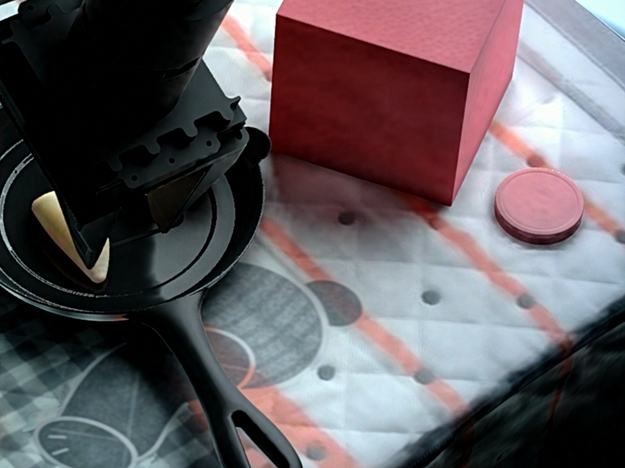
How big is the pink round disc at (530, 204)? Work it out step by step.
Actual span ≈ 4.5 cm
Edge pixels: (495, 197), (582, 215)
Span in pixels = √((582 - 495)² + (215 - 197)²) = 89 px
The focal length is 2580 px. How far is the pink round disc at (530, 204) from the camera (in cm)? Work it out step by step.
Depth = focal length · actual span / span in pixels = 2580 · 4.5 / 89 = 130.4 cm
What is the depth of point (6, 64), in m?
1.157
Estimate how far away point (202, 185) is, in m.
1.193
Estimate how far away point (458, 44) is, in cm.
124.3
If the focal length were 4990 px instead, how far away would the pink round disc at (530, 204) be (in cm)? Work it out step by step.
Depth = focal length · actual span / span in pixels = 4990 · 4.5 / 89 = 252.3 cm
